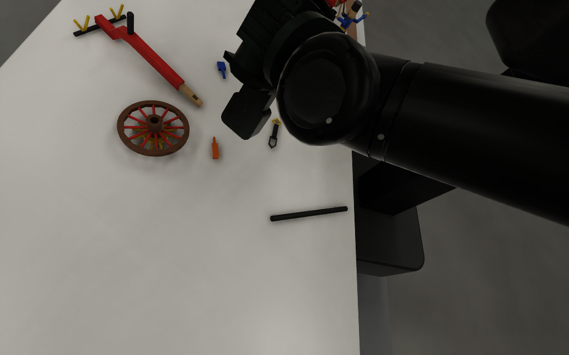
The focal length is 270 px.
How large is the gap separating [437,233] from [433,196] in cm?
82.3

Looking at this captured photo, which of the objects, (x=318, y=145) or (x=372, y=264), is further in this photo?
(x=372, y=264)

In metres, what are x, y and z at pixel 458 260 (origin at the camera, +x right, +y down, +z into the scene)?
(1.035, 0.499, 1.586)

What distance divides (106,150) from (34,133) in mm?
89

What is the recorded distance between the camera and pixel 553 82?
19.86 inches

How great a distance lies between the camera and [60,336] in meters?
0.289

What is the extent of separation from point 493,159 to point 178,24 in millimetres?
608

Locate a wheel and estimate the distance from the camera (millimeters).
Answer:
[154, 134], 403 millimeters

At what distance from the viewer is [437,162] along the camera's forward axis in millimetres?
166

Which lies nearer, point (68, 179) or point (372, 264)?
point (68, 179)

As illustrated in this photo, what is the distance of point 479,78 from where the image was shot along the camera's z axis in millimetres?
156

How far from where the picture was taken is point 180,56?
0.516 metres

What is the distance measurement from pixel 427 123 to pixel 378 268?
1065mm

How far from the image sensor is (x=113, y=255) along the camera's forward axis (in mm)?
338

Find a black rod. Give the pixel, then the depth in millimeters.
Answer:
[287,216], 438 millimeters

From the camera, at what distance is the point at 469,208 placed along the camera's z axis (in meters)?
1.830

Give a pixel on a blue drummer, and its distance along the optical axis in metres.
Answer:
(358, 4), 0.464 metres

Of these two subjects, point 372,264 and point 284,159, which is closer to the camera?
point 284,159

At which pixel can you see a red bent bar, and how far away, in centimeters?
[161,70], 45.7 centimeters

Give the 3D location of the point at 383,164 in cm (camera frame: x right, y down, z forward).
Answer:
(38.0, -5.0, 102.4)

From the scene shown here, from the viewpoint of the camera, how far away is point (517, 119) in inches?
5.51
